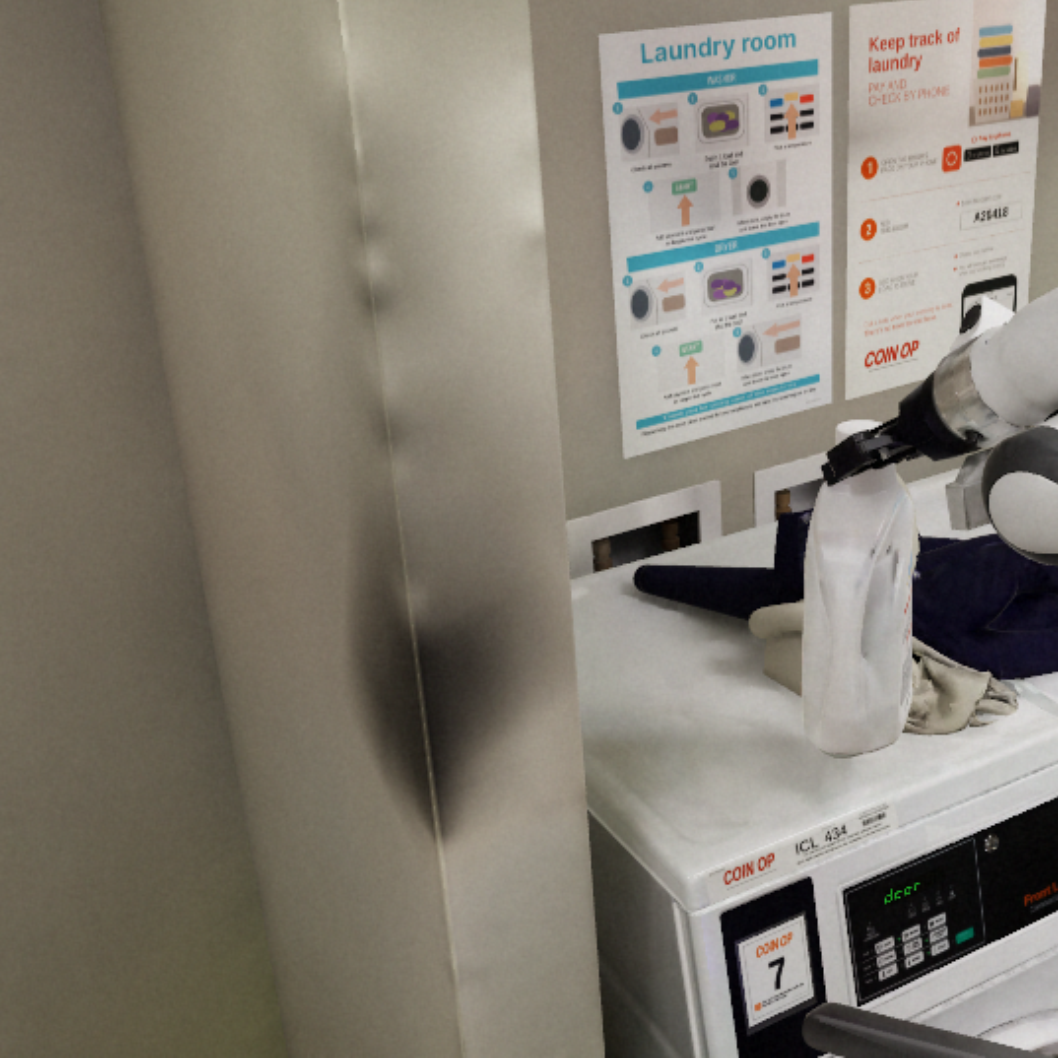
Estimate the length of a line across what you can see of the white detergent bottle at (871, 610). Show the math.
Physical size ≈ 10.3 cm
Edge pixels: (804, 610), (911, 611)
Apparent size = sqrt((911 - 804)^2 + (611 - 610)^2) = 107 px
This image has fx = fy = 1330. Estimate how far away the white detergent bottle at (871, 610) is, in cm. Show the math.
Depth = focal length * physical size / apparent size = 1330 * 10.3 / 107 = 128.0 cm
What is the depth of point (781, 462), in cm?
216.0
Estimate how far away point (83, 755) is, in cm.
168.5
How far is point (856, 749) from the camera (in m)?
1.25
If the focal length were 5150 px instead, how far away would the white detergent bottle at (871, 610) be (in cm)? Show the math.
Depth = focal length * physical size / apparent size = 5150 * 10.3 / 107 = 495.7 cm
